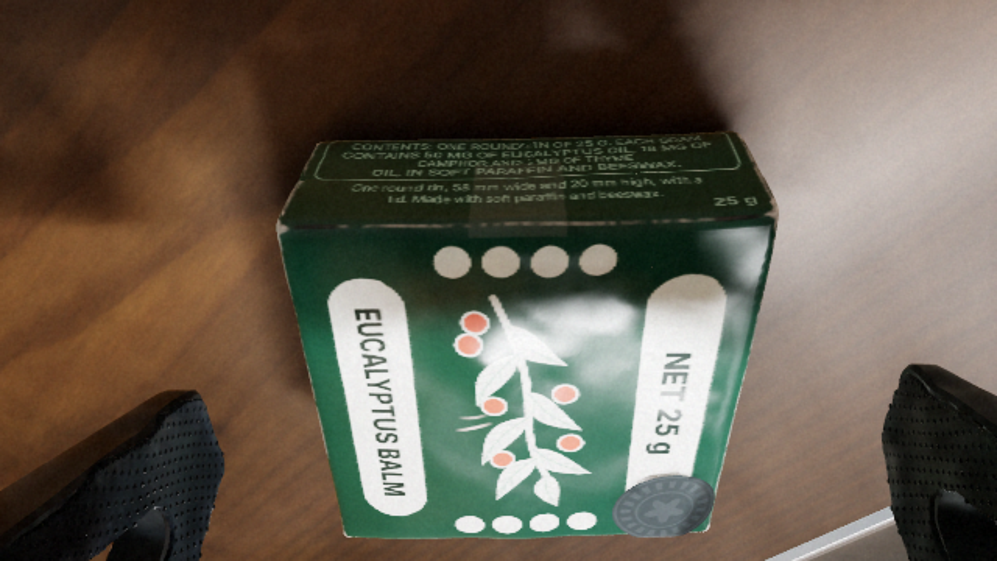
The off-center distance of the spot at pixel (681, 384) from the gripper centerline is 0.8in right.
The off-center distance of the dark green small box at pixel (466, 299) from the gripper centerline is 0.4in left.
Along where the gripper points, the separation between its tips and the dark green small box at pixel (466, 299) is 0.3in.
